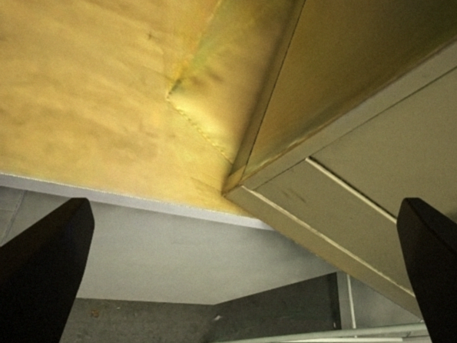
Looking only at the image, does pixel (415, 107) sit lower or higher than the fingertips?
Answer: Higher.
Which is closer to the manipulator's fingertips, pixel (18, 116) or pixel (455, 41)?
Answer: Pixel (455, 41).
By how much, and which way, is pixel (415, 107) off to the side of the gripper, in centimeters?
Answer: 11.8 cm right.
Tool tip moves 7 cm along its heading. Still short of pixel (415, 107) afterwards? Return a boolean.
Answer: True
